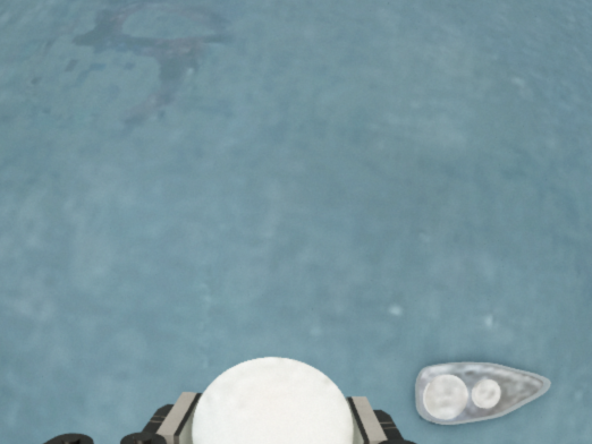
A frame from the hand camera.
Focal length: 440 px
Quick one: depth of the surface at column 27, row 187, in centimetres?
27.1 cm.

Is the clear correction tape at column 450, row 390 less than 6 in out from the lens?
No.

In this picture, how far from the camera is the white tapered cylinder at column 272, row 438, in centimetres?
11.6 cm.

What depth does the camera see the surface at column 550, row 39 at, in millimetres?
328 mm.

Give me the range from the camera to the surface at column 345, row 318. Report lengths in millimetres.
246 mm.

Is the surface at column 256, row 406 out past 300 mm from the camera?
No.

